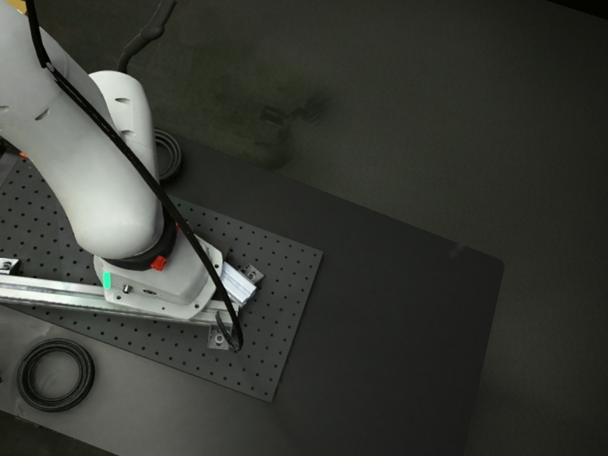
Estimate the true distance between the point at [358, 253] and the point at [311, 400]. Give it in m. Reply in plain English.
Best guess: 0.30 m.
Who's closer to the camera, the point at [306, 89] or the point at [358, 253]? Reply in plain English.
Closer: the point at [358, 253]
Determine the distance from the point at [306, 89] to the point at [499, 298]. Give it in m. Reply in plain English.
Estimated: 0.99 m.
